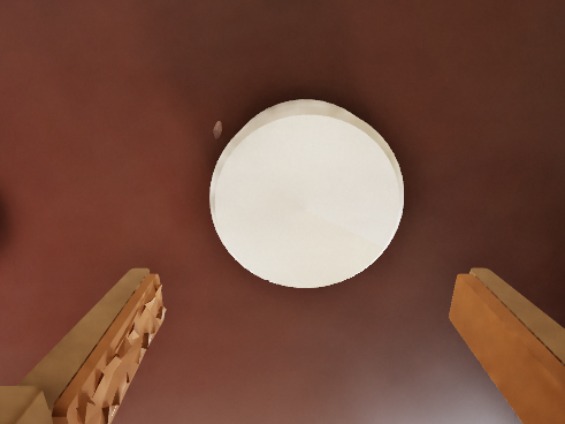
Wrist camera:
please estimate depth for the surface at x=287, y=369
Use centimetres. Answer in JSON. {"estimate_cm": 14.0}
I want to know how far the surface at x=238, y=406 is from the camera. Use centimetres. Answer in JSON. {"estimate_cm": 14.9}
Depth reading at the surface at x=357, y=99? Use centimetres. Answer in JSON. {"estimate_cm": 10.1}
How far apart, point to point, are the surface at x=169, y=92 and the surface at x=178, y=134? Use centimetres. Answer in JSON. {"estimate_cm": 1.2}
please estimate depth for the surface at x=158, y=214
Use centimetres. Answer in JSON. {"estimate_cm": 11.6}
